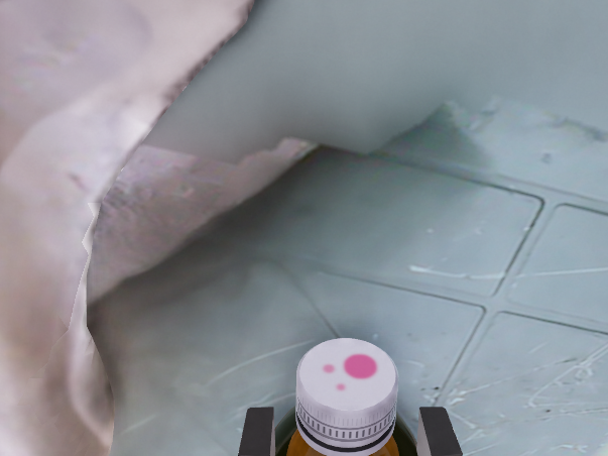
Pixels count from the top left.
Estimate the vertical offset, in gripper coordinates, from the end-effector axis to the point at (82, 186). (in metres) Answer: 0.07 metres up
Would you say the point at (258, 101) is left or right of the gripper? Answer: Left
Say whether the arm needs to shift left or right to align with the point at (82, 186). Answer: Left
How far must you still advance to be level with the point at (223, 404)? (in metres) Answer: 0.04 metres
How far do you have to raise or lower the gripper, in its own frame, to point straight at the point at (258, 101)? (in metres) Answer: 0.09 metres up
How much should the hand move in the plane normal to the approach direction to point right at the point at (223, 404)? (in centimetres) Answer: 4 centimetres to the left / 2 centimetres down
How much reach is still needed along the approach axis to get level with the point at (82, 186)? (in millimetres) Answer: 15 millimetres
